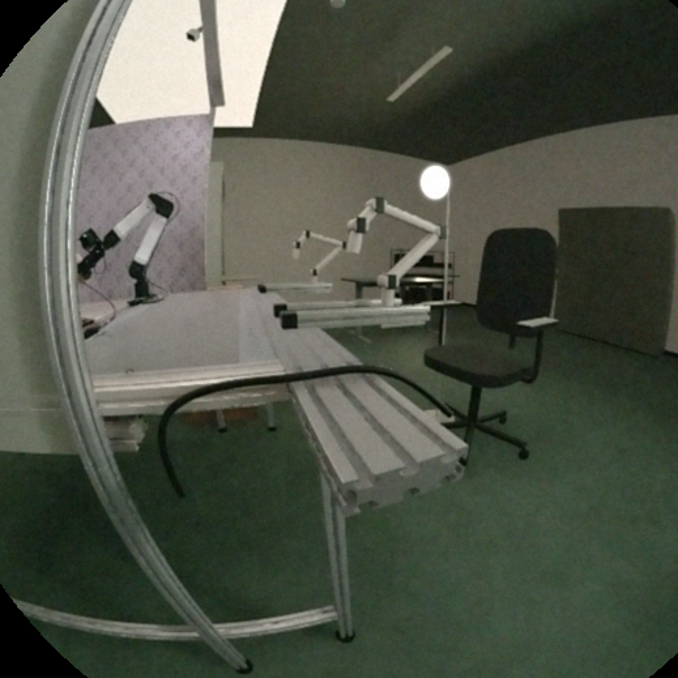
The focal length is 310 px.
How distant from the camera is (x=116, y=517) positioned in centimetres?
26.4

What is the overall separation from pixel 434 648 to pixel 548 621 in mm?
335

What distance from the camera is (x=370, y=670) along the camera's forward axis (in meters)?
0.434

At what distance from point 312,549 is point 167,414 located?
881 mm

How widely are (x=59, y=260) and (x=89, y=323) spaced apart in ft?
1.540

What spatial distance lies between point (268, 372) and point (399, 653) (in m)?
0.800

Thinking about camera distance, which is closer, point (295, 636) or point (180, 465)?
point (295, 636)

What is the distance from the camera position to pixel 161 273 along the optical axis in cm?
131.9

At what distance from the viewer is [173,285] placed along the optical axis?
4.432ft

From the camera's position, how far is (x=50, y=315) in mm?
204

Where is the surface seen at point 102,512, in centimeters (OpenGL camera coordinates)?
(-99.8, -71.5, -87.3)

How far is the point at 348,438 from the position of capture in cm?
20.5

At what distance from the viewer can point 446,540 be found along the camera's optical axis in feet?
2.823

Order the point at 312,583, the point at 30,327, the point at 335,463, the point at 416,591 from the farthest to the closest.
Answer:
the point at 312,583, the point at 416,591, the point at 30,327, the point at 335,463

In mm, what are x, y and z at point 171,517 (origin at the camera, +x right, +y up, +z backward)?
(-667, -693, -943)

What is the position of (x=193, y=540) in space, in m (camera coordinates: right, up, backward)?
(-0.534, -0.713, -0.857)

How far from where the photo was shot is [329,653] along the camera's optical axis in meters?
0.491

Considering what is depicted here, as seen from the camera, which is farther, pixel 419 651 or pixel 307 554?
pixel 307 554

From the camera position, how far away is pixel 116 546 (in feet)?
2.413

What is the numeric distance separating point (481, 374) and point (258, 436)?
117.1 cm

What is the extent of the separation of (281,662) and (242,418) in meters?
1.420

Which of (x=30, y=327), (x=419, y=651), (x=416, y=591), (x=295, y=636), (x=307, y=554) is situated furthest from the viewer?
(x=307, y=554)

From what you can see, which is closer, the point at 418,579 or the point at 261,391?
the point at 261,391
